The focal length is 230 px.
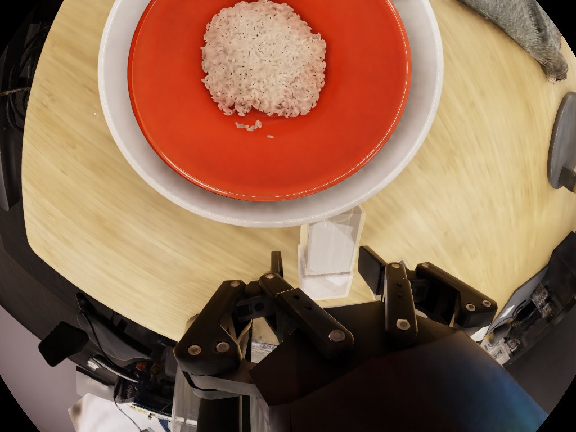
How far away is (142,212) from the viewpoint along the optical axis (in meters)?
0.158

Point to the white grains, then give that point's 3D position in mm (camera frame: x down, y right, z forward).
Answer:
[260, 46], at (-82, -14, 88)

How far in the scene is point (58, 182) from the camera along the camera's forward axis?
13.3 centimetres

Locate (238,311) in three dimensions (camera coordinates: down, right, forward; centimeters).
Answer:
(4.9, -2.5, 10.8)

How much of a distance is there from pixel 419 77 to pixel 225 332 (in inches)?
5.45

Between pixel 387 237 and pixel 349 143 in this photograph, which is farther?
pixel 387 237

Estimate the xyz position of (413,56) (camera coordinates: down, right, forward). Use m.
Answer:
(-0.076, 0.059, 0.077)

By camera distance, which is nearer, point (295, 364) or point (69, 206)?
point (295, 364)

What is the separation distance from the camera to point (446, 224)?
0.184 m

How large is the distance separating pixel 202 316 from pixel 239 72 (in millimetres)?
116

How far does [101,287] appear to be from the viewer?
0.213 meters

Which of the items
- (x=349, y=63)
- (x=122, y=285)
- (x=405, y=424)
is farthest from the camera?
(x=122, y=285)

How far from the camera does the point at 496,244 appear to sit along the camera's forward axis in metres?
0.213

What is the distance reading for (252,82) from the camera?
10.1 centimetres

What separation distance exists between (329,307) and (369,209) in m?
0.099

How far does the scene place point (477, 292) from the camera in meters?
0.080

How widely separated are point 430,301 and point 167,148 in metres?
0.163

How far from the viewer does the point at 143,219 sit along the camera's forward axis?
0.162 meters
